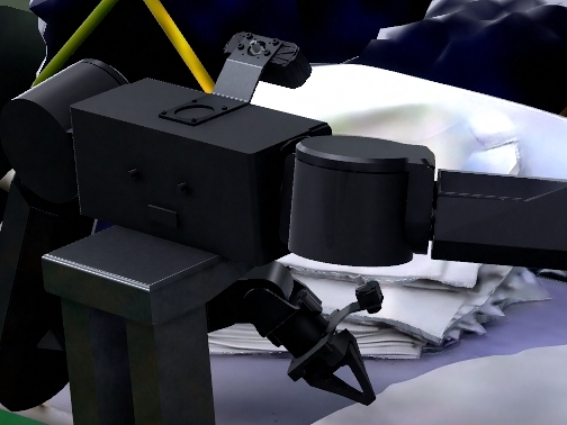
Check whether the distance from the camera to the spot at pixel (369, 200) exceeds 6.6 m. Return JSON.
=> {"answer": false}
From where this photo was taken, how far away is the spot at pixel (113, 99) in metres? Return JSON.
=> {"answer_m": 3.3}
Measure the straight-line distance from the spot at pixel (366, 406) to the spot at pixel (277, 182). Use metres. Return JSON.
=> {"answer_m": 0.7}
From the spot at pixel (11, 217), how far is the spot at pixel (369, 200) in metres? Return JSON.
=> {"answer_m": 0.5}
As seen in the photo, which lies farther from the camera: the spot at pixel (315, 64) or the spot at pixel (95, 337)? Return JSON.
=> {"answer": "spot at pixel (315, 64)"}
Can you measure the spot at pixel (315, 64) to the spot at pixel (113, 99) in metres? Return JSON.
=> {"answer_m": 1.1}
